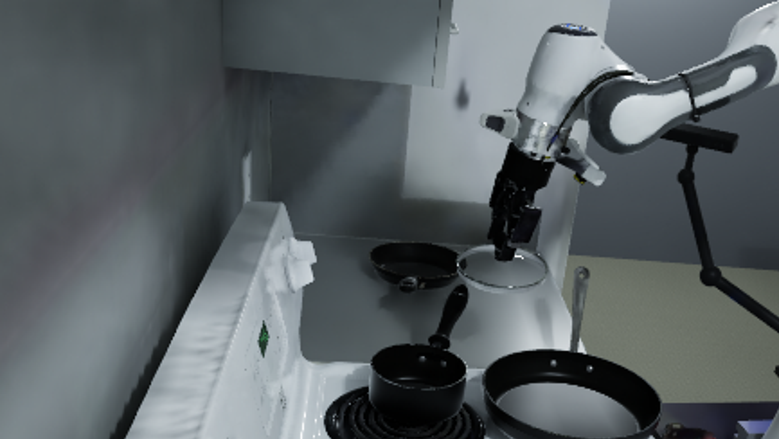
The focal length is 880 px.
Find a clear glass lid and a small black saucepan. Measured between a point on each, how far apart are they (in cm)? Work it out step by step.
Clear glass lid: pixel (486, 263), depth: about 138.2 cm
Small black saucepan: pixel (427, 393), depth: about 124.3 cm
Difference across the image: about 21.1 cm
Depth difference = 138.2 - 124.3 = 13.9 cm
Distance = sqrt(difference across the image^2 + depth difference^2) = sqrt(21.1^2 + 13.9^2) = 25.3 cm
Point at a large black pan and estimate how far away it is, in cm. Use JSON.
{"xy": [547, 402], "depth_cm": 137.1}
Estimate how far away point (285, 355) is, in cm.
109.0
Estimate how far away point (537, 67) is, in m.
1.226
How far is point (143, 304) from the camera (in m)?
0.851
